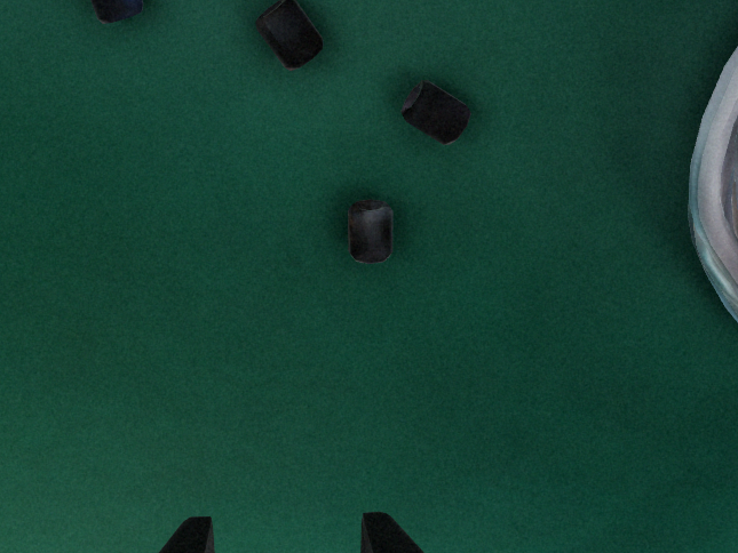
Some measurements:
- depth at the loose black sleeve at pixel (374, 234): 155mm
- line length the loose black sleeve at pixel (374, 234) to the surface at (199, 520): 63mm
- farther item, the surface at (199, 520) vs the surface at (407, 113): the surface at (407, 113)
